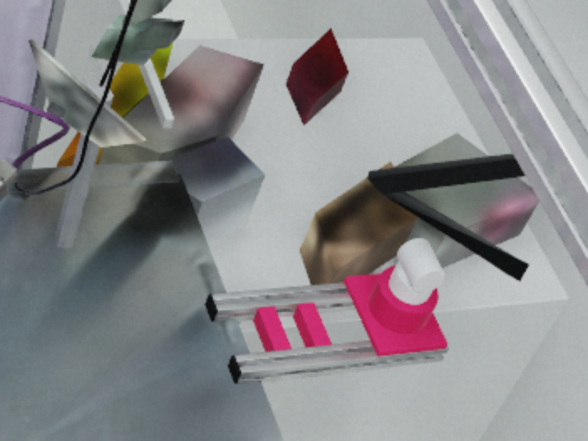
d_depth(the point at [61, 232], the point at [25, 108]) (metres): 0.60
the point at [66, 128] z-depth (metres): 1.41
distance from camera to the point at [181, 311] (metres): 1.98
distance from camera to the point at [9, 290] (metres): 1.93
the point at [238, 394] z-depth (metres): 1.91
